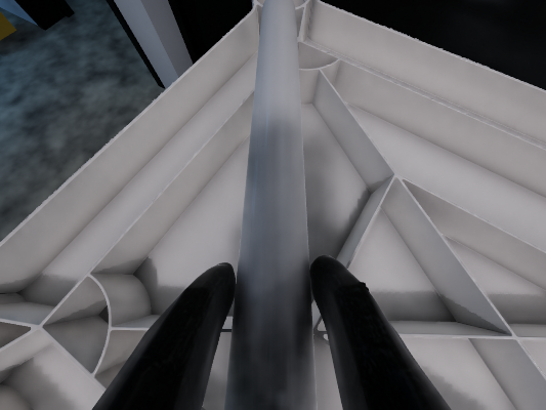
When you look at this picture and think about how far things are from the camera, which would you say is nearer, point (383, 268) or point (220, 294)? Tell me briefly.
Comparing how far point (383, 268) and point (220, 294) are from the camera, the nearer is point (220, 294).
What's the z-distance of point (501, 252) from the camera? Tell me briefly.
Point (501, 252) has a depth from the camera of 0.138 metres.
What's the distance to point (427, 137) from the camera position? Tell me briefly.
Measured from the camera, point (427, 137) is 0.183 metres away.
